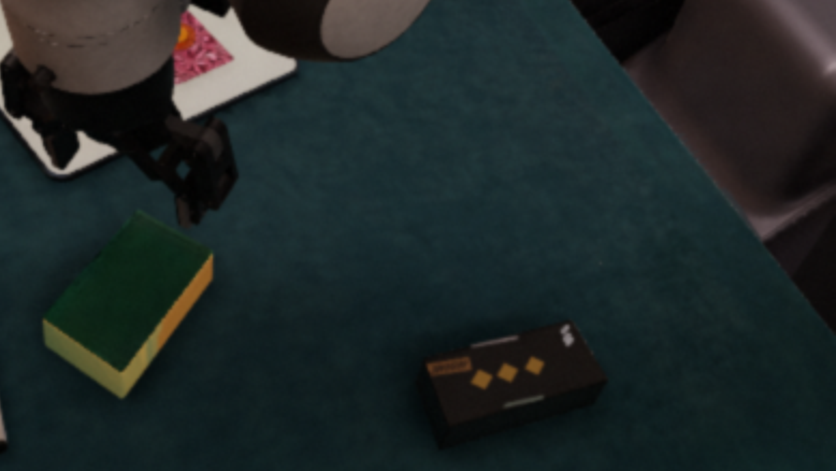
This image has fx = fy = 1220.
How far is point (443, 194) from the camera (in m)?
0.903
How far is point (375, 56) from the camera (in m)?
0.993
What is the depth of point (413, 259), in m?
0.860
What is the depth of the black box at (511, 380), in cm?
77.9
